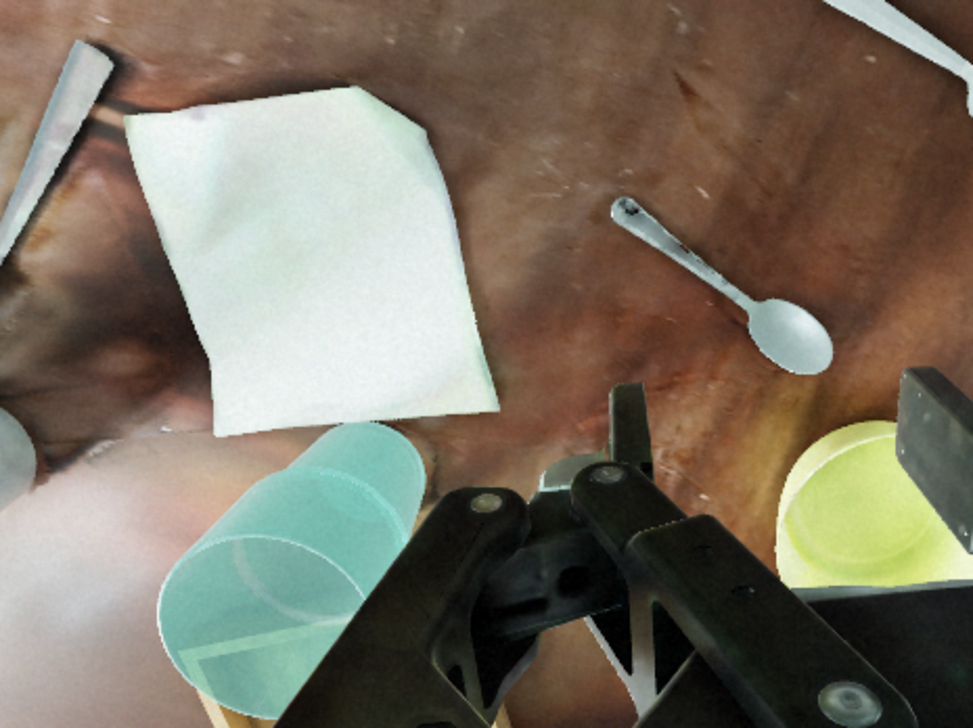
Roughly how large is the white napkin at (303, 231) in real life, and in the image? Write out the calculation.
Actual size ≈ 16.4 cm
Endpoints: (271, 98), (349, 422)
Size in pixels = √((349 − 271)² + (422 − 98)²) = 333 px
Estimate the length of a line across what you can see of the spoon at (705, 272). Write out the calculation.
Actual size ≈ 13.5 cm
Endpoints: (613, 204), (828, 365)
Size in pixels = √((828 − 613)² + (365 − 204)²) = 269 px
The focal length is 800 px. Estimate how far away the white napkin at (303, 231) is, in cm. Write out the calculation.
Depth = focal length × actual size ÷ size in pixels = 800 × 16.4 ÷ 333 = 39.4 cm
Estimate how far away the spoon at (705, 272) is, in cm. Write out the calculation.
Depth = focal length × actual size ÷ size in pixels = 800 × 13.5 ÷ 269 = 40.1 cm
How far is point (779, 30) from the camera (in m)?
0.37
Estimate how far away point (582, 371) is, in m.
0.42
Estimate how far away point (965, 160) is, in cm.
39.1
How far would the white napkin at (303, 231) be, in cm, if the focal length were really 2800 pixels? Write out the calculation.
Depth = focal length × actual size ÷ size in pixels = 2800 × 16.4 ÷ 333 = 137.9 cm
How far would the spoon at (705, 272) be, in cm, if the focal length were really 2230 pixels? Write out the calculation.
Depth = focal length × actual size ÷ size in pixels = 2230 × 13.5 ÷ 269 = 111.9 cm
